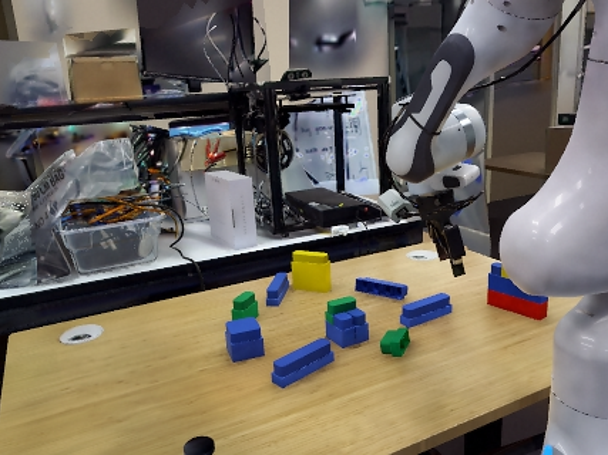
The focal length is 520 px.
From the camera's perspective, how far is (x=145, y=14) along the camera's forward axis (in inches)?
72.54

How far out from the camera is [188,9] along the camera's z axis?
1.931m

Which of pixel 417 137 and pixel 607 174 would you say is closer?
pixel 607 174

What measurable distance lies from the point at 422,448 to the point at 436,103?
1.639 ft

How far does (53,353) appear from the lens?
108.7cm

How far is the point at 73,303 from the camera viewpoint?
1379 mm

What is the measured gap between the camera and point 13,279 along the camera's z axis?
4.422 feet

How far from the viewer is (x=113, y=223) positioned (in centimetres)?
140.9

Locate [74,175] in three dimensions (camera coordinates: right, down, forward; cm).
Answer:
(-61.5, -14.0, 142.7)

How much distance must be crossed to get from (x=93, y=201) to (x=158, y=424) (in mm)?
837

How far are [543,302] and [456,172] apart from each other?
382 millimetres

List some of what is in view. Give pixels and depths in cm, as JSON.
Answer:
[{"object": "blue toy brick", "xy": [341, 327], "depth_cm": 102.4}, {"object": "upright yellow toy brick", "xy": [311, 269], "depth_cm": 130.7}, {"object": "small green toy brick", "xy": [397, 349], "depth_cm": 97.5}, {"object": "white box", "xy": [222, 206], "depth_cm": 158.6}, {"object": "plastic bag", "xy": [39, 265], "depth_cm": 135.1}]

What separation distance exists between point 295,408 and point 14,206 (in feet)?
3.365

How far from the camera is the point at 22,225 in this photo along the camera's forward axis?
139.5 centimetres

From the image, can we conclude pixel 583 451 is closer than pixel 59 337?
Yes

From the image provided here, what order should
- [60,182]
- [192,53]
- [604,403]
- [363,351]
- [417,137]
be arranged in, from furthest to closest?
[192,53], [60,182], [363,351], [417,137], [604,403]

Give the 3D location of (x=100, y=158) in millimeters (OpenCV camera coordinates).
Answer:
(-545, -185, 1422)

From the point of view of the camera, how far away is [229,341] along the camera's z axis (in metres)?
1.004
